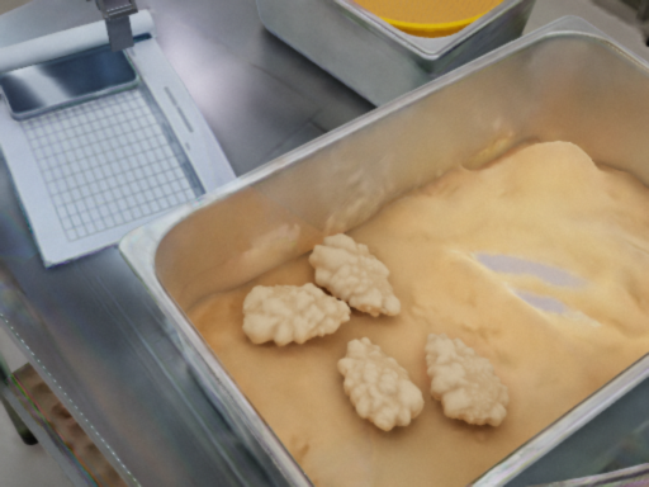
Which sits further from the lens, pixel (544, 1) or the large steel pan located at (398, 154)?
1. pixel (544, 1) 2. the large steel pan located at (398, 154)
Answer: 1
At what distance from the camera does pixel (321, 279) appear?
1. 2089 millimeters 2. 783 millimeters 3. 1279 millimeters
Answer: 2
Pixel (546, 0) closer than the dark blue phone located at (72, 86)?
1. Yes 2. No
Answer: 2
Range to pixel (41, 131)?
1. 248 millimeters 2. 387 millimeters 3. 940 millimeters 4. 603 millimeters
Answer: 3
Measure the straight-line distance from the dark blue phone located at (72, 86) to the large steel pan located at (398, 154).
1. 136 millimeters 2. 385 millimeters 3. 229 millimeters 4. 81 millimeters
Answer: 2
